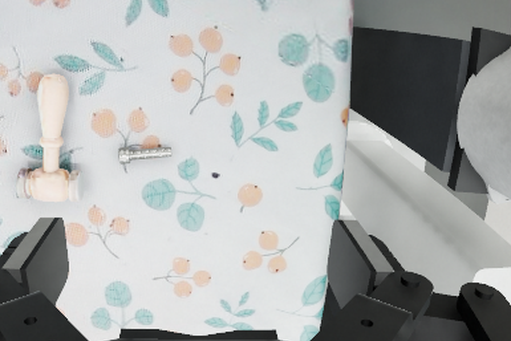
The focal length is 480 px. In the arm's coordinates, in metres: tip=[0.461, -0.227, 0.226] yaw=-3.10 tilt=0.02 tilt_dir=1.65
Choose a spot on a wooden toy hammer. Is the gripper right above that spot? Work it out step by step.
Wooden toy hammer: pixel (61, 187)
Going straight down, the gripper lands at: (198, 95)
Error right in the picture: about -0.126 m
Error up in the picture: about -0.080 m
Picture right, in the arm's axes = (cos(yaw), sin(yaw)) = (cos(-3.10), sin(-3.10)) = (-0.999, -0.042)
Picture up, in the arm's axes = (-sin(yaw), cos(yaw)) = (0.042, -0.999)
Move = error right * picture right + error up * picture up = -0.126 * (-0.999, -0.042) + (-0.080) * (0.042, -0.999) = (0.123, 0.085) m
Goal = tip + move = (0.461, -0.227) + (0.123, 0.085) = (0.584, -0.142) m
Length of the move = sqrt(0.123^2 + 0.085^2) = 0.150 m
Lined up (within 0.02 m)? 0.150 >= 0.02, so no
